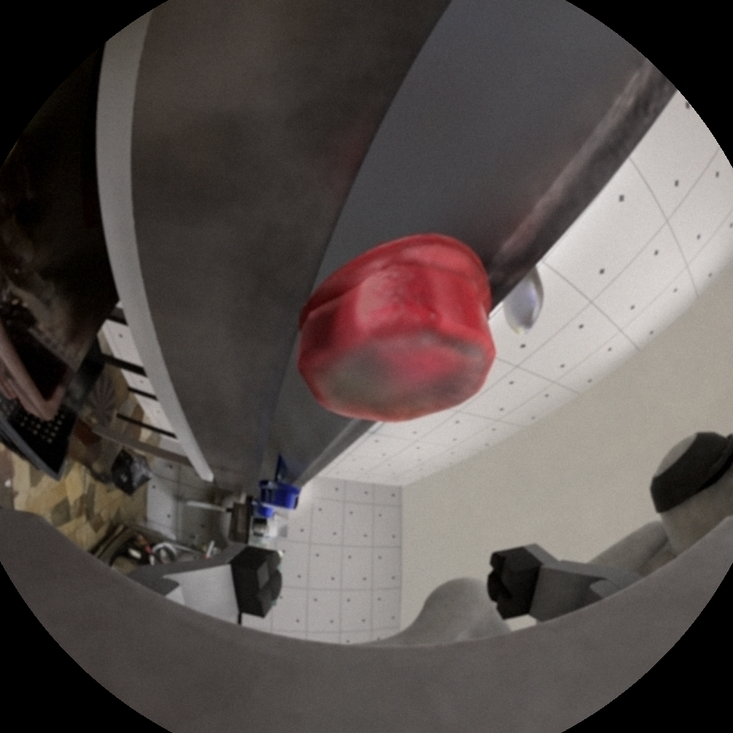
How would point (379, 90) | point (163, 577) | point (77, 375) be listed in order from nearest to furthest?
point (163, 577), point (379, 90), point (77, 375)

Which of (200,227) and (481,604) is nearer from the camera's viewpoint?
(200,227)

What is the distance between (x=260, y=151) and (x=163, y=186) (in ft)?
0.166

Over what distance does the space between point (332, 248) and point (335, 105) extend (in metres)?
0.058

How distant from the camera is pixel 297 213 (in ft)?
0.348

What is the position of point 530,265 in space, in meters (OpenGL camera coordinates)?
(0.041, 0.025, -0.061)

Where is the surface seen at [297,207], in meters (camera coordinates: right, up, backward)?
(-0.028, 0.066, -0.104)

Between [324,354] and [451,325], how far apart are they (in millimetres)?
22

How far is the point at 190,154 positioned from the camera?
0.257ft

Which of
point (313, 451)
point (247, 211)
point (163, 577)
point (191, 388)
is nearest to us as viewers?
point (163, 577)

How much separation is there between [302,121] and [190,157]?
5.0 cm

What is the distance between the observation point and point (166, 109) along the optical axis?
0.195 feet

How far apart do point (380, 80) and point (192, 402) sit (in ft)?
0.982

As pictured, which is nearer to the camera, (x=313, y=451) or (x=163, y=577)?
(x=163, y=577)

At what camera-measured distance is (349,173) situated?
9.2cm

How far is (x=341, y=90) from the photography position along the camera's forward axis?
0.065 m

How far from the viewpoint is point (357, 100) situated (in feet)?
0.223

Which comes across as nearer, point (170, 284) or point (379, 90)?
point (379, 90)

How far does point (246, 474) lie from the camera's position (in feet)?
1.633

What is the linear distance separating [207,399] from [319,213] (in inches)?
8.50

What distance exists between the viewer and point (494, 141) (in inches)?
1.89

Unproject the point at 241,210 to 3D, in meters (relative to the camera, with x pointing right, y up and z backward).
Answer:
(-0.054, 0.068, -0.103)

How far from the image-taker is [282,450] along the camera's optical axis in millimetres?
262
